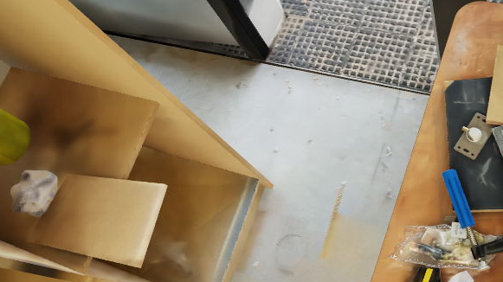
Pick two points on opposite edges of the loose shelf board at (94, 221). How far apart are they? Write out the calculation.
True size ≈ 17.0 cm
Edge pixels: (86, 255), (105, 178)
Apparent size = √((105 - 86)² + (255 - 178)²) = 79 px
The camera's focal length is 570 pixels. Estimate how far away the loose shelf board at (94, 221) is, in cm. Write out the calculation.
Depth = focal length × true size / apparent size = 570 × 17.0 / 79 = 122.7 cm
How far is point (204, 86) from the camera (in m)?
2.199
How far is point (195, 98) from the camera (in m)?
2.189
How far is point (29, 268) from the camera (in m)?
1.036
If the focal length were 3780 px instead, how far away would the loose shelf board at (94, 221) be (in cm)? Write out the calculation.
Depth = focal length × true size / apparent size = 3780 × 17.0 / 79 = 813.4 cm
